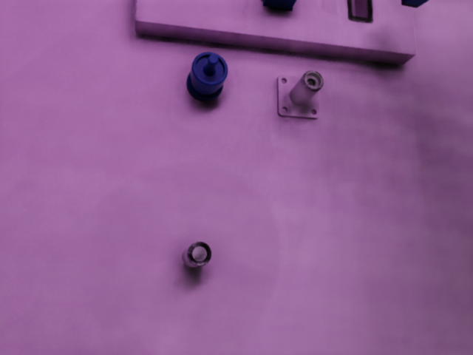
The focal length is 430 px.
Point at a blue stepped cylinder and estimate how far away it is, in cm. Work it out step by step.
Location: (205, 89)
Edge pixels: (190, 71), (223, 82)
Span in the image = √((223 − 190)² + (82 − 71)²) = 35 px
Actual span ≈ 1.2 cm
Depth = focal length × actual span / span in the image = 430 × 1.2 / 35 = 14.7 cm
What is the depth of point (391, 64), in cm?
19.1
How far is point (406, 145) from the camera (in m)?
0.18
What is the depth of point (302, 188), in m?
0.17
